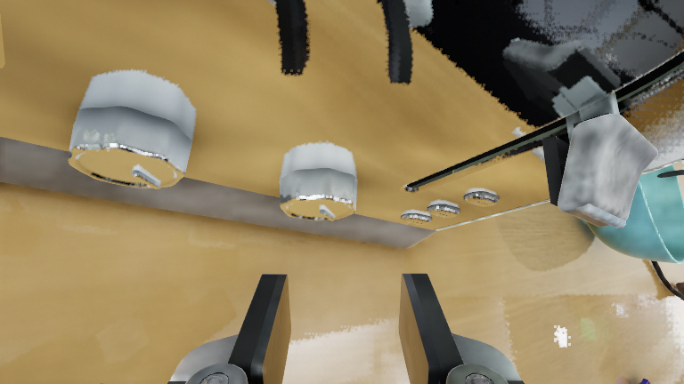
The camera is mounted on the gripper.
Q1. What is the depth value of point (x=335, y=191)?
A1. The depth is 119 millimeters.

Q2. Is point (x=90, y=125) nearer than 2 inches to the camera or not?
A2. no

